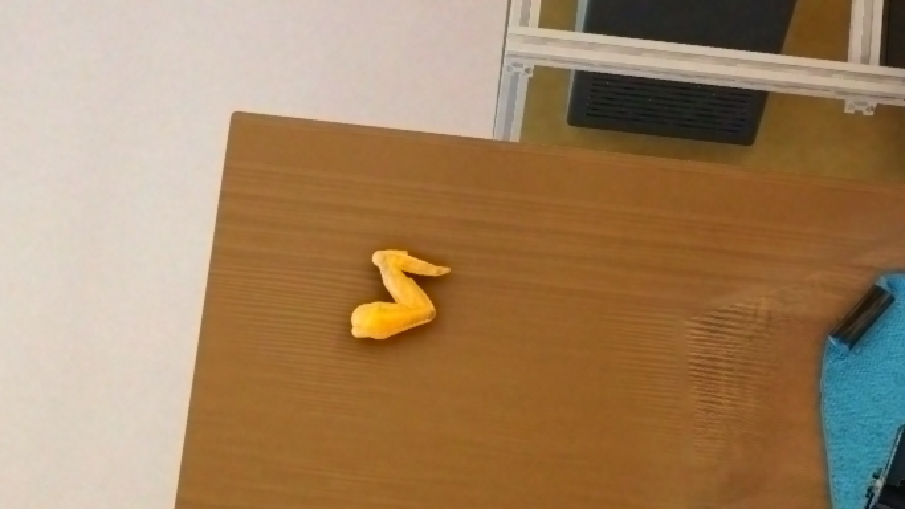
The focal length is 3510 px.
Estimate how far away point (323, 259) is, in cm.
233.7
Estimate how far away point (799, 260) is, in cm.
233.1
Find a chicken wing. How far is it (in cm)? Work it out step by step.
Position in the image: (416, 308)
Opposite edges: (385, 337), (413, 258)
Apparent size = √((413 − 385)² + (337 − 258)²) = 84 px
Real size ≈ 5.8 cm
Distance = focal length × real size / apparent size = 3510 × 5.8 / 84 = 242.4 cm
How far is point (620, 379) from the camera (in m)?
2.300
